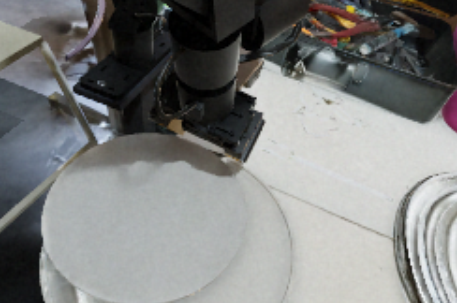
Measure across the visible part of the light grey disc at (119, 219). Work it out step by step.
True size: about 20.8 cm
Edges: (41, 219), (246, 219)
Size in the image = 246 - 41 = 205 px
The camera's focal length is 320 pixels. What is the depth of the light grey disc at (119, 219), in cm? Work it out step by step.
Depth = focal length * true size / size in the image = 320 * 20.8 / 205 = 32.5 cm
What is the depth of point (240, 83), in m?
0.34
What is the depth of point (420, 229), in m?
0.39
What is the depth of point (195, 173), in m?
0.39
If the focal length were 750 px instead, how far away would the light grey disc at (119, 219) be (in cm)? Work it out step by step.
Depth = focal length * true size / size in the image = 750 * 20.8 / 205 = 76.1 cm
